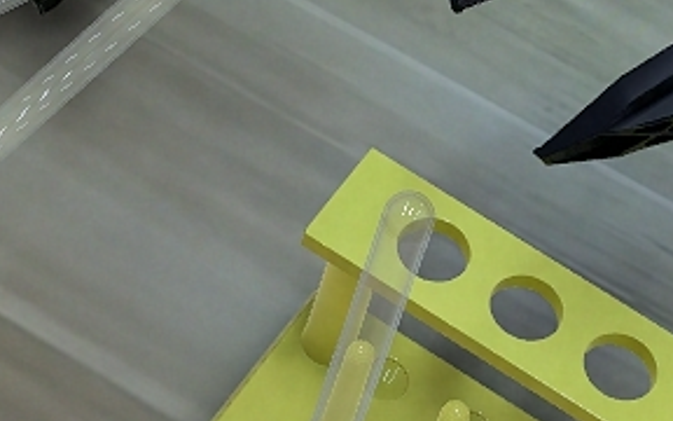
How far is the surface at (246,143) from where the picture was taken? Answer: 0.753m.
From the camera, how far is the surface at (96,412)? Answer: 0.687m.
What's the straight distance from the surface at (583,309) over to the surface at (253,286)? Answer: 0.138m.
